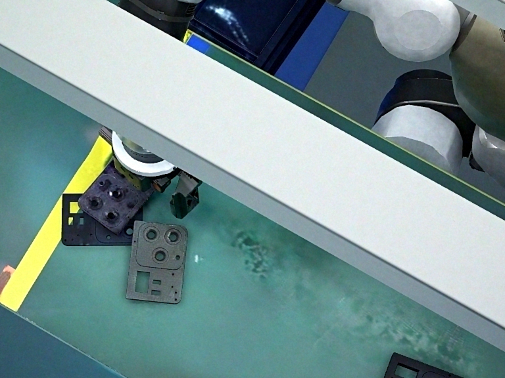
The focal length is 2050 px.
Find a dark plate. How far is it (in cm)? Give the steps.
Location: (131, 195)
Edge pixels: (95, 179), (136, 213)
Span in pixels = sqrt((136 - 95)**2 + (213 - 179)**2) = 53 px
Physical span ~ 5.1 cm
Depth = focal length * physical span / span in pixels = 2050 * 5.1 / 53 = 197.3 cm
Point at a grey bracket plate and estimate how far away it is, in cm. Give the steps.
Location: (145, 253)
Edge pixels: (153, 301), (161, 223)
Span in pixels = sqrt((161 - 153)**2 + (301 - 223)**2) = 78 px
Physical span ~ 7.4 cm
Depth = focal length * physical span / span in pixels = 2050 * 7.4 / 78 = 194.5 cm
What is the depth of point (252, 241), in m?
1.89
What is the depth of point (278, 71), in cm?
247.8
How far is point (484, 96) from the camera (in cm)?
164.9
